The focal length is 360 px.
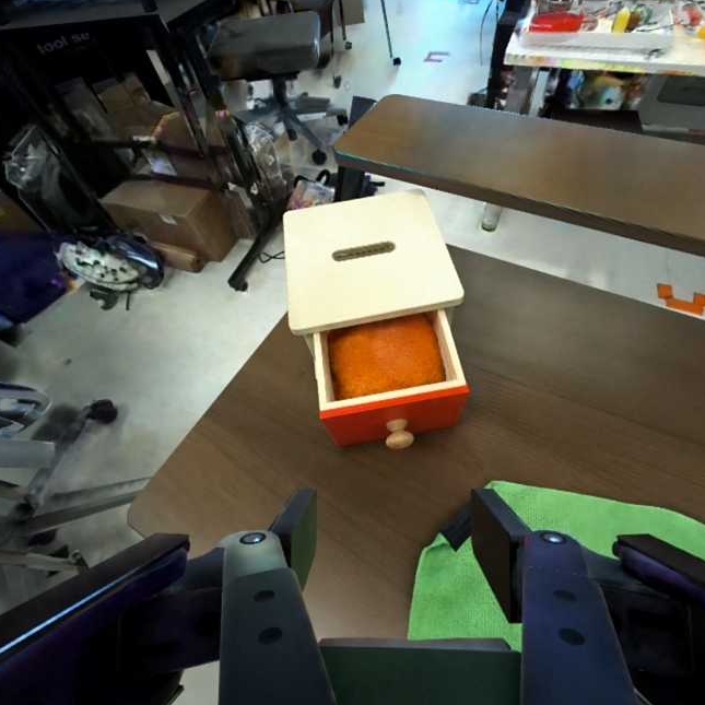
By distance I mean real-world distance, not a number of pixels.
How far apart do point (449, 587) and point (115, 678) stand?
0.863 feet

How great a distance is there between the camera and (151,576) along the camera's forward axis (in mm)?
74

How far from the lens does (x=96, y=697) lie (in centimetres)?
7.4

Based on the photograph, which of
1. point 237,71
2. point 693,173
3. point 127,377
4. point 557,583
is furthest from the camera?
point 237,71

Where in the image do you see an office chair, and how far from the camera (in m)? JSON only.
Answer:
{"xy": [270, 54], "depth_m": 1.472}

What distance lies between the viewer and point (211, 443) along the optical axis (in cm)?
37.7

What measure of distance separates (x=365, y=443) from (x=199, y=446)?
0.544 ft

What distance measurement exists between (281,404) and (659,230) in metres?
0.38

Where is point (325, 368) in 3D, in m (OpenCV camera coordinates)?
(-0.021, 0.013, 0.304)

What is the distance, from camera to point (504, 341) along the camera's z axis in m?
0.39

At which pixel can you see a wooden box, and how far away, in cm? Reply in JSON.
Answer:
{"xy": [406, 256], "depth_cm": 32.4}

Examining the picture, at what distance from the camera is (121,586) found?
0.230 ft

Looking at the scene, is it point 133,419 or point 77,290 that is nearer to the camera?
point 133,419

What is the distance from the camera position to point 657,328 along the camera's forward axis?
371 millimetres

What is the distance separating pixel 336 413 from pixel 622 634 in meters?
0.21

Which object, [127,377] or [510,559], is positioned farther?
[127,377]

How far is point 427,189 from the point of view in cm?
166.4

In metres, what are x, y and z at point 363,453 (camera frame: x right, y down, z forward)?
(0.012, 0.095, 0.350)

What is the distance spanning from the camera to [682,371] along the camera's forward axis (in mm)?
343
